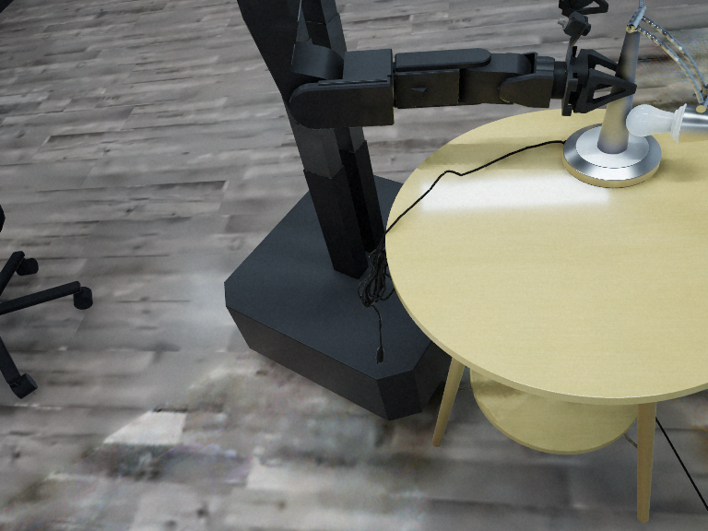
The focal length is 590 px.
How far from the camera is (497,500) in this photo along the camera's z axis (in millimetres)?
1364

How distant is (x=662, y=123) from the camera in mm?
891

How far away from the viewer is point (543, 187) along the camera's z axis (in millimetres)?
989

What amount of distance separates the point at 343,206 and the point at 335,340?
1.081 feet

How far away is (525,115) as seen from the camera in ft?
3.686

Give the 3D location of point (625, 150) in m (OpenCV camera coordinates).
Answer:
(0.449, -0.190, 0.971)

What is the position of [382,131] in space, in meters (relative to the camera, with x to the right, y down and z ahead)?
(0.114, -0.542, 2.371)

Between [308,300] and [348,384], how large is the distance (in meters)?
0.242

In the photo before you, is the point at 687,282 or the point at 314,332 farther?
the point at 314,332

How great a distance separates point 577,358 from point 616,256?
0.625 feet

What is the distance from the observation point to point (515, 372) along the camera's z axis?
77.4 centimetres

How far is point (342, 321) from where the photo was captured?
4.811 feet

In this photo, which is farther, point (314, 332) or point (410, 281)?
point (314, 332)

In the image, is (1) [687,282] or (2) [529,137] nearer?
(1) [687,282]

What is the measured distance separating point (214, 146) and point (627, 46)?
6.404 ft

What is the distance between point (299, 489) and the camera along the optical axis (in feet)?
4.807

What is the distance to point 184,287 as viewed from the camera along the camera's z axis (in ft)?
6.545
